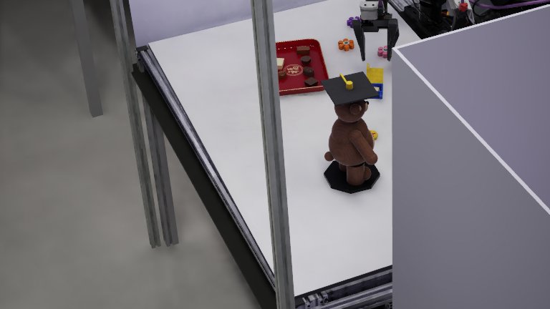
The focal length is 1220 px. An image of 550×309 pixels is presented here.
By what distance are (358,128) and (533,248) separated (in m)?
1.405

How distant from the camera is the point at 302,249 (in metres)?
2.720

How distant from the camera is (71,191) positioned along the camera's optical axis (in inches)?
164.01

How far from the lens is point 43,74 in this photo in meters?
4.764

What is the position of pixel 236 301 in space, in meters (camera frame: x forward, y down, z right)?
(3.691, 0.444, -0.116)

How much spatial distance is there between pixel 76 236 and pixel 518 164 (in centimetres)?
236.5

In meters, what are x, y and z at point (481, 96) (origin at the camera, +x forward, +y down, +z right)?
(1.747, -0.082, 0.295)

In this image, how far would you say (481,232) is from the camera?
1533 millimetres

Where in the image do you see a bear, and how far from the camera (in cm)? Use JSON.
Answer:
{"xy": [344, 177], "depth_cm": 290.2}

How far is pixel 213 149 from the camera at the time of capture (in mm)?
3036

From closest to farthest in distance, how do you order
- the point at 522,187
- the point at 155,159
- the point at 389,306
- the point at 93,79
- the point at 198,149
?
1. the point at 522,187
2. the point at 389,306
3. the point at 198,149
4. the point at 155,159
5. the point at 93,79

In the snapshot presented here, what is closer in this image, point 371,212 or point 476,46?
point 476,46

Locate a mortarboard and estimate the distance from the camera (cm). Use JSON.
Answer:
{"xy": [360, 88], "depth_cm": 275.9}

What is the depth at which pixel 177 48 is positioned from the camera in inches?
134.66

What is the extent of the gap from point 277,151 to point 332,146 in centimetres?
60.8

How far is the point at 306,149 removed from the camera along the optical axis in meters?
3.013

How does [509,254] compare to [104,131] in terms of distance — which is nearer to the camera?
[509,254]

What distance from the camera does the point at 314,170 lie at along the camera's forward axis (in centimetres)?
294.5

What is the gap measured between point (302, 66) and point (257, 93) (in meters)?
0.166
